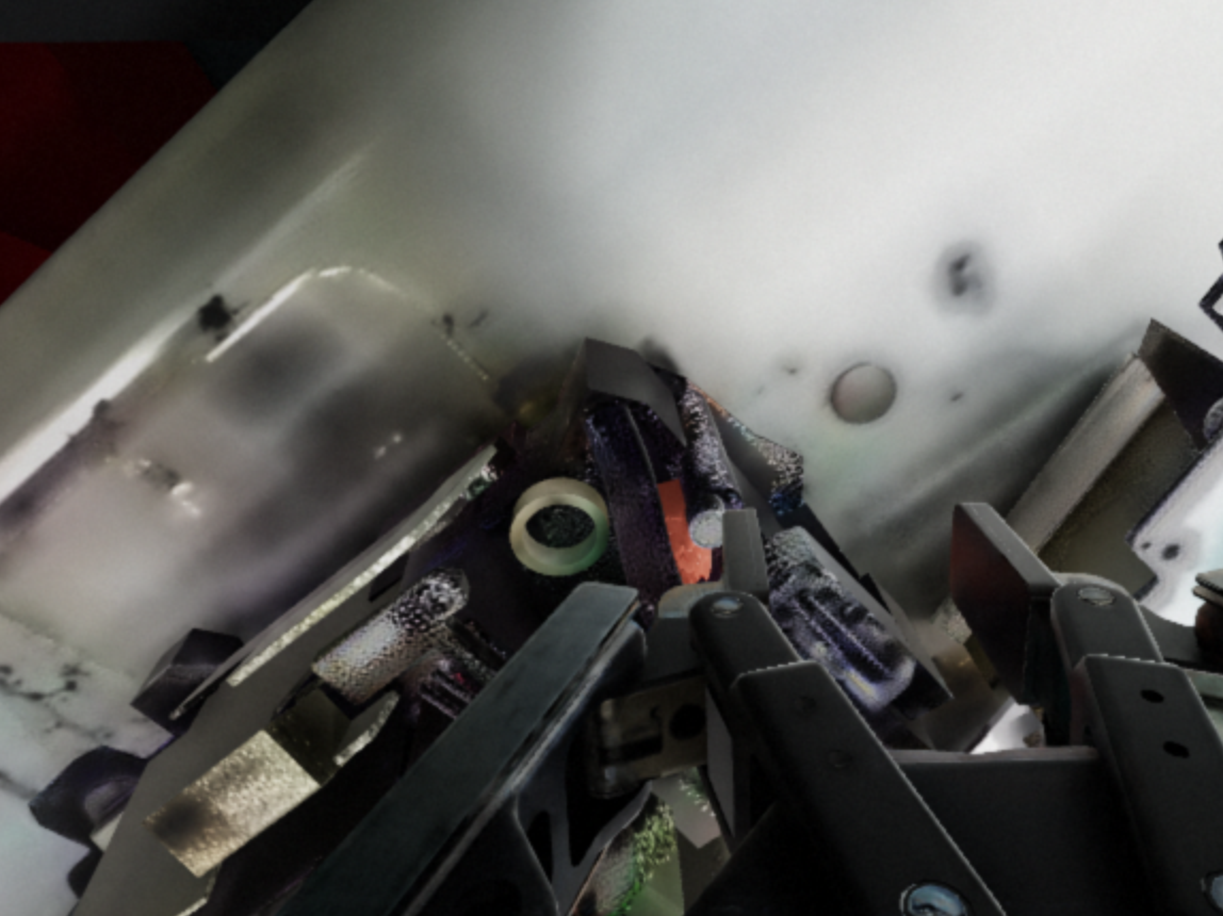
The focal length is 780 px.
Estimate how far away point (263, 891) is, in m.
0.23
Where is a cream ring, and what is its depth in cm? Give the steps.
Position in the image: (574, 561)
Edge pixels: (559, 477), (559, 575)
Size in the image = 575 - 477 = 98 px
True size ≈ 3.4 cm
Depth = focal length × true size / size in the image = 780 × 3.4 / 98 = 27.1 cm
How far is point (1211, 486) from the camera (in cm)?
22.1
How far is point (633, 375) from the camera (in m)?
0.28
